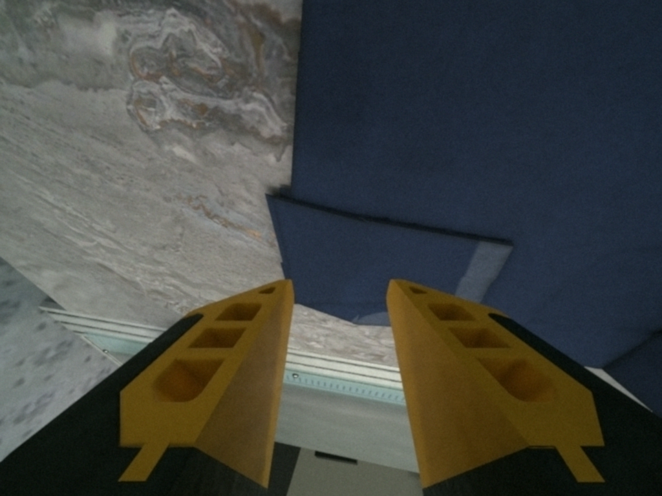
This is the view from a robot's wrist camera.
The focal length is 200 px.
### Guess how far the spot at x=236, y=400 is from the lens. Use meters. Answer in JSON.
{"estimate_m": 0.042}

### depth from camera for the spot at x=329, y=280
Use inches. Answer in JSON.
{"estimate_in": 7.2}

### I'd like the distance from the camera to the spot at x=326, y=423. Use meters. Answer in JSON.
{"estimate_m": 0.482}

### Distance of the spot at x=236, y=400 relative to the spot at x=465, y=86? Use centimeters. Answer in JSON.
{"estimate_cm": 14.7}

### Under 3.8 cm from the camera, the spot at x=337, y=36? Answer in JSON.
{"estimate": false}

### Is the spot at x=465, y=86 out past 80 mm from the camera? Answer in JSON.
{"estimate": true}

